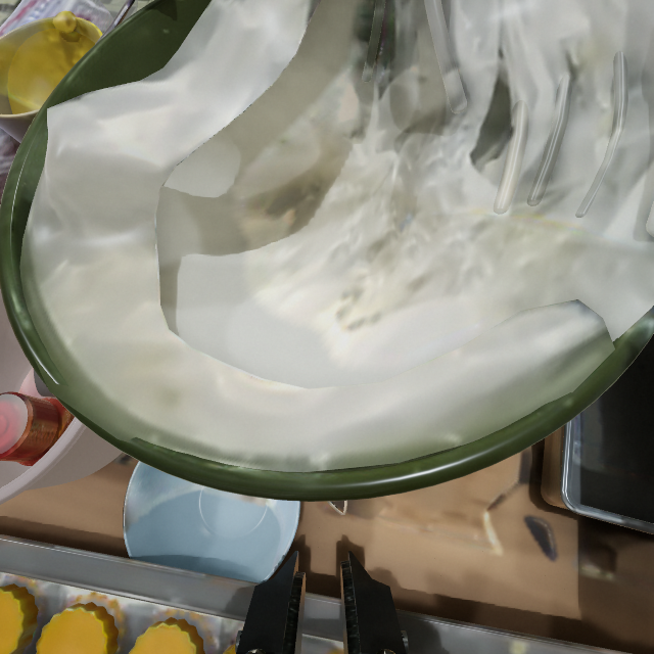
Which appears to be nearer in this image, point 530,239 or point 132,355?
point 132,355

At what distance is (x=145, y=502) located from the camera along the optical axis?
20.3 centimetres

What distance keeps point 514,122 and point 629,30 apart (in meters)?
0.044

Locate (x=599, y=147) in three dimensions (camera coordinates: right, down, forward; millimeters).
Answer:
(104, -69, 154)

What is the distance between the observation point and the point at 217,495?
22.6 cm

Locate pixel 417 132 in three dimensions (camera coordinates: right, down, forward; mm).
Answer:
(47, -102, 211)

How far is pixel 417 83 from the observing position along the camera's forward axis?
210 millimetres

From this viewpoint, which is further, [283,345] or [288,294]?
[288,294]

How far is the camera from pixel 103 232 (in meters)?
0.165

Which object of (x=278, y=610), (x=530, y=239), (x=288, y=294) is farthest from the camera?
(x=288, y=294)

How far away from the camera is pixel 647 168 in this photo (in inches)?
5.48

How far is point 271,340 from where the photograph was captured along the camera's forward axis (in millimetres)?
169

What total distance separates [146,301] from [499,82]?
0.168 meters

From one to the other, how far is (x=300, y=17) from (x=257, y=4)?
0.016 m

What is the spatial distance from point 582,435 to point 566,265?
0.120 m

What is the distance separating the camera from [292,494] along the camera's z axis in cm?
11.4

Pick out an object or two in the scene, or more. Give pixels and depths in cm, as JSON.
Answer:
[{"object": "green rimmed bowl", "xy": [182, 466], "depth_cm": 12.0}]

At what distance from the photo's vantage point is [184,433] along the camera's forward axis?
0.125 m
